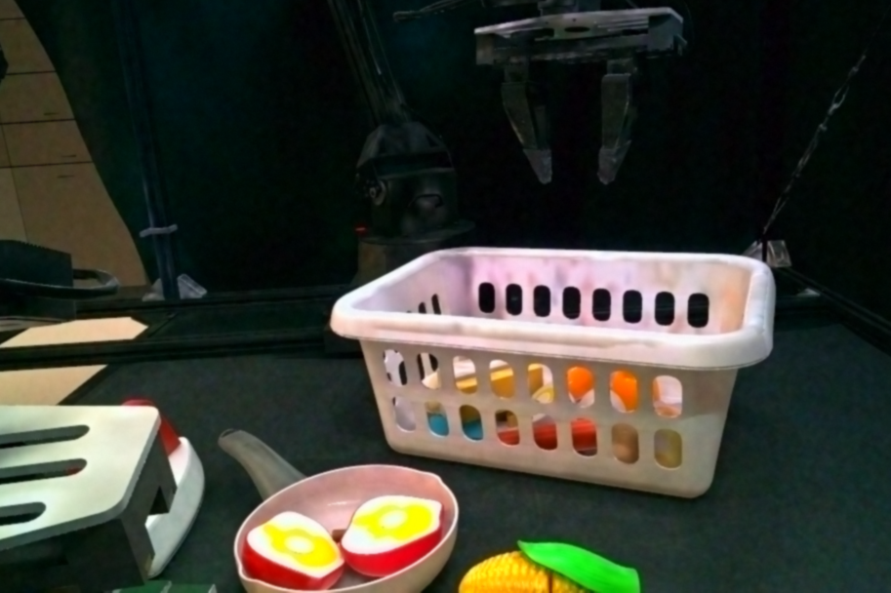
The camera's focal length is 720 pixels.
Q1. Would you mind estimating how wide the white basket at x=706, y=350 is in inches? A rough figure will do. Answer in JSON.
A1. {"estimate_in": 9}

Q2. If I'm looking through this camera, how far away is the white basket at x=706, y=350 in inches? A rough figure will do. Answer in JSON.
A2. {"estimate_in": 15}

